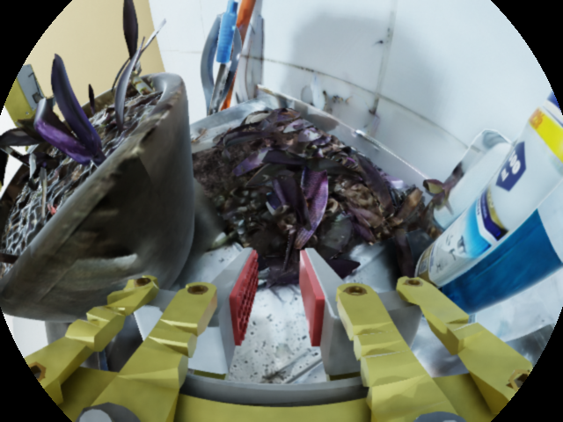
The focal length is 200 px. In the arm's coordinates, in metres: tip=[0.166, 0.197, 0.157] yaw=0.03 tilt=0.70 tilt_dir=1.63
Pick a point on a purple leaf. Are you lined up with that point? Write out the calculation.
Purple leaf: pixel (318, 191)
Spot straight below the gripper: (281, 296)
Offset right in the picture ≈ 0.035 m
Offset up in the picture ≈ 0.086 m
Picture right, in the arm's axes = (cos(yaw), sin(yaw)) = (cos(0.03), sin(0.03)) = (1.000, 0.030)
Picture up, in the arm's axes = (-sin(yaw), cos(yaw)) = (-0.030, 1.000)
Move = offset right × picture right + offset up × picture up = 0.035 × (1.000, 0.030) + 0.086 × (-0.030, 1.000) = (0.032, 0.087) m
New position = tip + move = (0.166, 0.197) + (0.032, 0.087) = (0.198, 0.284) m
Length of the move = √(0.032² + 0.087²) = 0.093 m
Lined up (within 0.02 m)? 0.093 ≥ 0.02, so no
